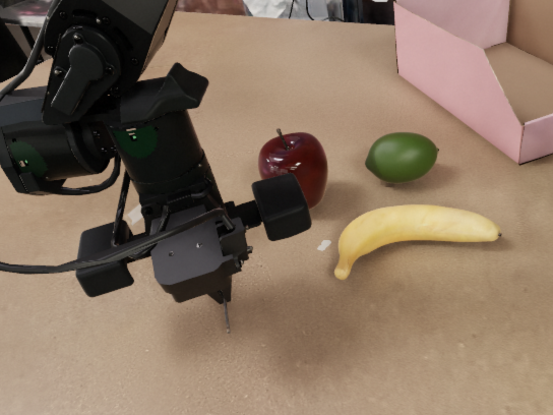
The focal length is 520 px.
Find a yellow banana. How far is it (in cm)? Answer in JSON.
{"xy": [406, 225], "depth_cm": 50.4}
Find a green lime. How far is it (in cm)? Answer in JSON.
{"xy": [409, 150], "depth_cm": 56.2}
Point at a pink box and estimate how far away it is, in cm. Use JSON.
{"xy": [507, 38], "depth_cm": 86.3}
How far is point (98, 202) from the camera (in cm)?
64.7
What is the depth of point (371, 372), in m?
0.412
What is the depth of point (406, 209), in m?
0.509
